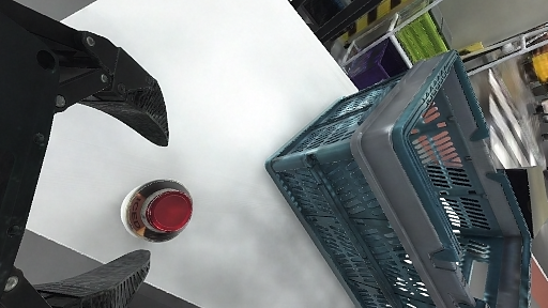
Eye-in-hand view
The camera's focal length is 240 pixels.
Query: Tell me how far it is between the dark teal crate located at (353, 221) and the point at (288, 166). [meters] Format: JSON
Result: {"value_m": 0.132}
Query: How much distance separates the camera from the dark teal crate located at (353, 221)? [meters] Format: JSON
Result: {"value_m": 0.370}
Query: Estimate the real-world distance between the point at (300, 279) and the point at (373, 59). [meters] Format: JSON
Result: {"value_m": 1.665}
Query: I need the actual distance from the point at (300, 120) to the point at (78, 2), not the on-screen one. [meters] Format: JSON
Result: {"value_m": 1.117}
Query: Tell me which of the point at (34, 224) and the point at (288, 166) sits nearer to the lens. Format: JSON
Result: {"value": "point at (34, 224)"}
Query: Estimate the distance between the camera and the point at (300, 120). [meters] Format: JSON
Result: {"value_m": 0.512}
